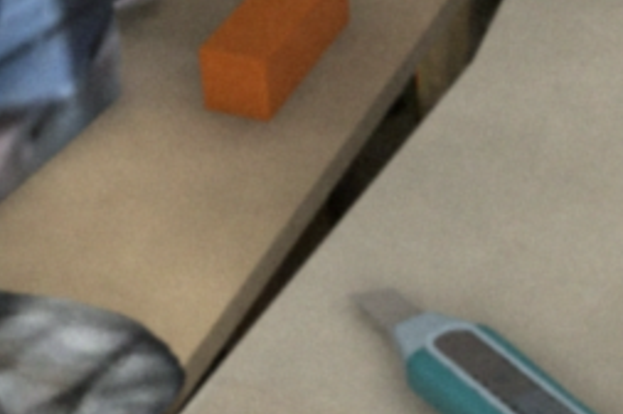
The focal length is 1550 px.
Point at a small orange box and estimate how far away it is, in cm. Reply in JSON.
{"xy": [257, 38], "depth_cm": 64.9}
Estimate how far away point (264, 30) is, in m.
0.654
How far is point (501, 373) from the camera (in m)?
0.469
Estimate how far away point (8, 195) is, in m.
0.608
